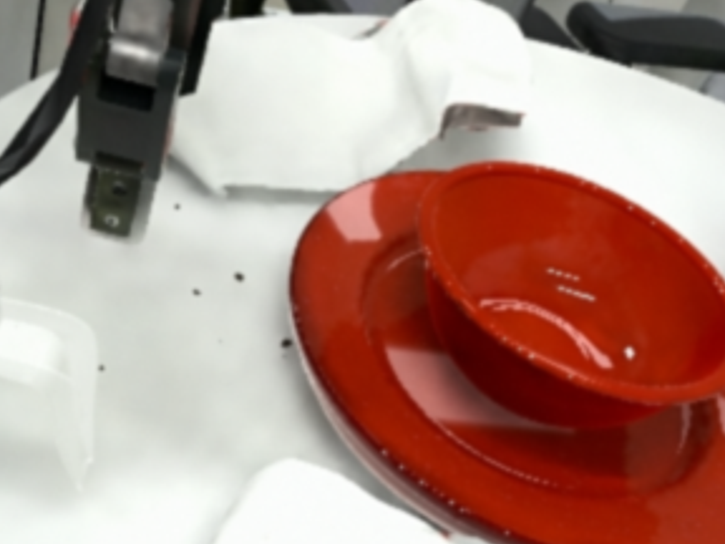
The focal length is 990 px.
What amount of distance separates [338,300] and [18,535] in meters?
0.182

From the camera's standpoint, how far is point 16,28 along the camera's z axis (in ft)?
5.115

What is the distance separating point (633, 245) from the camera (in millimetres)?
531

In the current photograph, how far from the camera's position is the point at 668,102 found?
84.5 centimetres

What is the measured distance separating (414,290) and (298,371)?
0.083 meters

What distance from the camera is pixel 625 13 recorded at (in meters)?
1.038

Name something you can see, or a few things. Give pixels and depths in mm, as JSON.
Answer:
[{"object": "white towel", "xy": [356, 94], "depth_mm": 619}, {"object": "red bowl", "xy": [570, 351], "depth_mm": 512}]

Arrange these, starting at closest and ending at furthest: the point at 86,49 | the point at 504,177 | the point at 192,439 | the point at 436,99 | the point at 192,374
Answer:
the point at 86,49, the point at 192,439, the point at 192,374, the point at 504,177, the point at 436,99

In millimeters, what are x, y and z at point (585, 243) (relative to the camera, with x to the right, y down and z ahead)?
(120, -16, 540)

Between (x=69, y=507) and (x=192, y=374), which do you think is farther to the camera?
(x=192, y=374)

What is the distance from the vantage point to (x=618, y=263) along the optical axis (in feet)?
1.756

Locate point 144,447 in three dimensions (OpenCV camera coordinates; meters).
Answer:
(-0.091, 0.073, 0.408)

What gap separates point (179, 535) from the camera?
38.3cm

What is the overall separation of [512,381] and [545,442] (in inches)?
1.85

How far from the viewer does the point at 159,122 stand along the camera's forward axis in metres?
0.256

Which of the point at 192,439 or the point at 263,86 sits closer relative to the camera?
the point at 192,439

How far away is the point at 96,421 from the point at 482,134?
0.384 m

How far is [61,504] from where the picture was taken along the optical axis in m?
0.376
